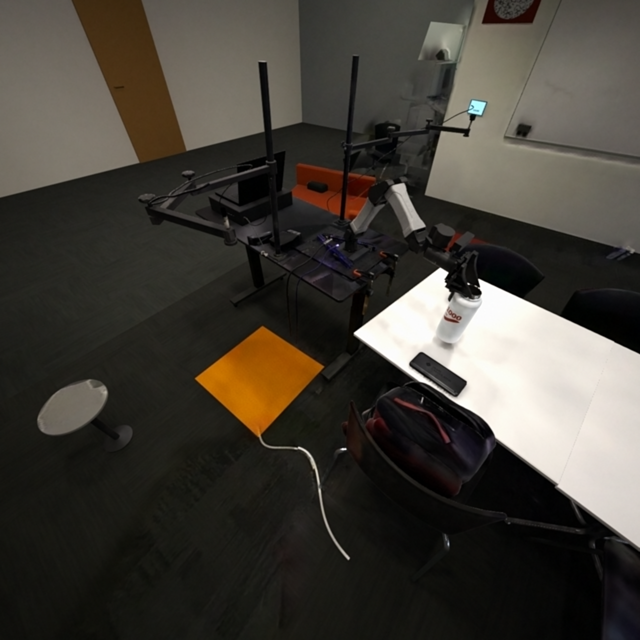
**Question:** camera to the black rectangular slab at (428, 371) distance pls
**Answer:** It's about 98.9cm away.

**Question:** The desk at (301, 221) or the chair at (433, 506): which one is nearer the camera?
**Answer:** I'd say the chair.

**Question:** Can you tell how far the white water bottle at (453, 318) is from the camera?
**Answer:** Around 96.5cm.

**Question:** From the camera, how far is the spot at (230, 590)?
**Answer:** Close to 112.5cm.

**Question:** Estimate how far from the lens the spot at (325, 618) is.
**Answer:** The spot at (325, 618) sits about 107.2cm away.

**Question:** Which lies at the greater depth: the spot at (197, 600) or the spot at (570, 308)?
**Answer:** The spot at (570, 308) is the farther one.

